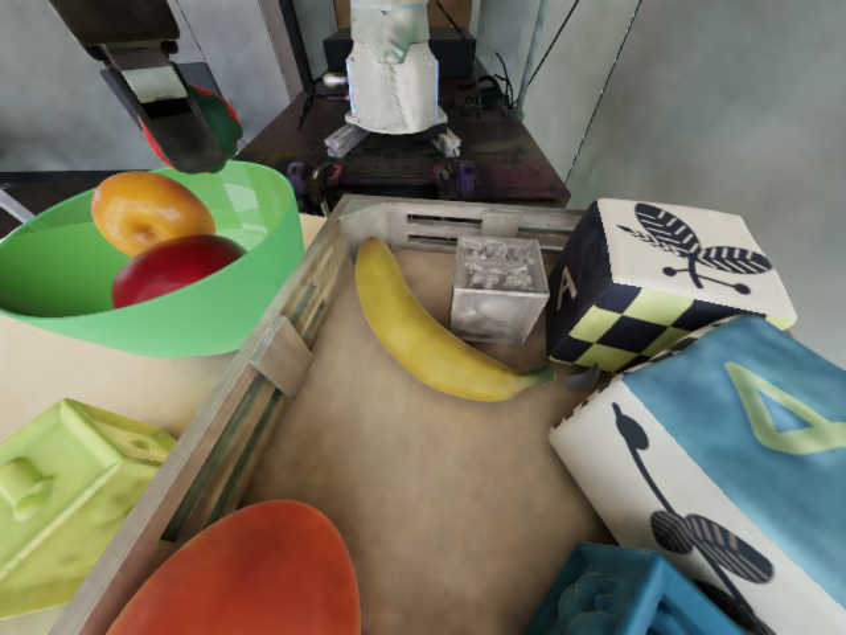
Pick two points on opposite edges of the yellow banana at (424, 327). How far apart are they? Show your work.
True span ≈ 13.3 cm
Endpoints: (355, 277), (515, 394)
Span in the image = sqrt((515 - 355)^2 + (394 - 277)^2) = 198 px
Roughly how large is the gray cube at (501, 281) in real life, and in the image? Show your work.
True span ≈ 7.3 cm
Endpoints: (496, 342), (505, 238)
Span in the image = sqrt((505 - 496)^2 + (342 - 238)^2) = 104 px
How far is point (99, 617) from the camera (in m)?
0.081
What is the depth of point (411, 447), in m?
0.150
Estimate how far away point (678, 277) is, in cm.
12.1
